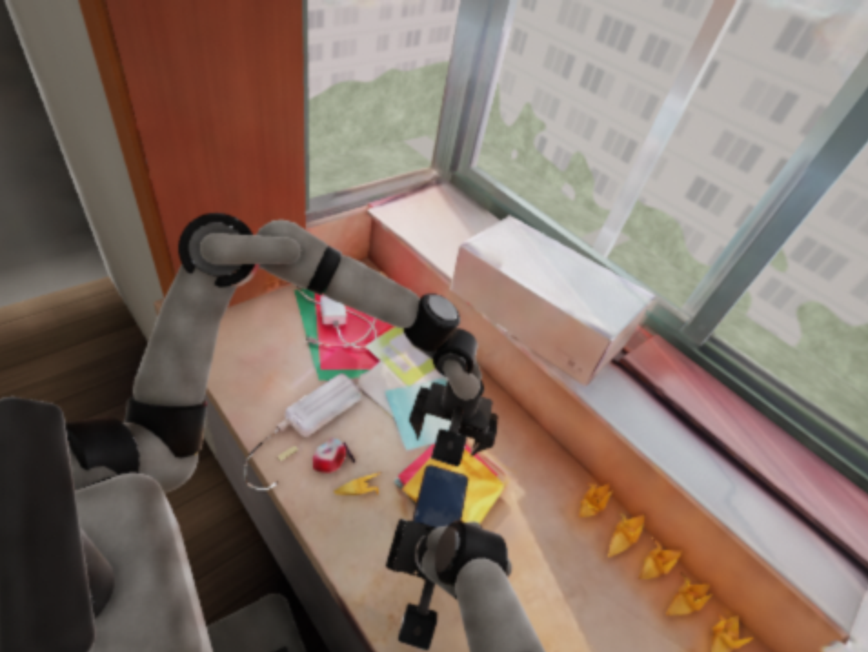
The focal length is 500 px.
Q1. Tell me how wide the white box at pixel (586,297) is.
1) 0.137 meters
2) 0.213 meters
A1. 2) 0.213 meters

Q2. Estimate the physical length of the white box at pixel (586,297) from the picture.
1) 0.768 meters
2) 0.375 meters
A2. 2) 0.375 meters

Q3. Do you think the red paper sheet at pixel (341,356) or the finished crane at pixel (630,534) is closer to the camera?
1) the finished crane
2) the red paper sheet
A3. 1) the finished crane

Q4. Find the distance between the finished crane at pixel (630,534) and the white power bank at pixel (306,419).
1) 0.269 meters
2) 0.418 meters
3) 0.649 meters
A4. 3) 0.649 meters

